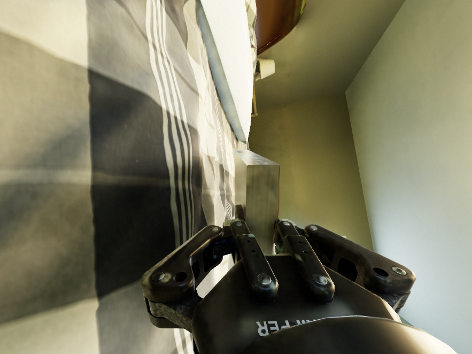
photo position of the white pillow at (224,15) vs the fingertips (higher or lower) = higher
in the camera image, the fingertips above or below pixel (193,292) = above
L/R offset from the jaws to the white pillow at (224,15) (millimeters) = left by 19
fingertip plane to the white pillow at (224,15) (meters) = 0.315
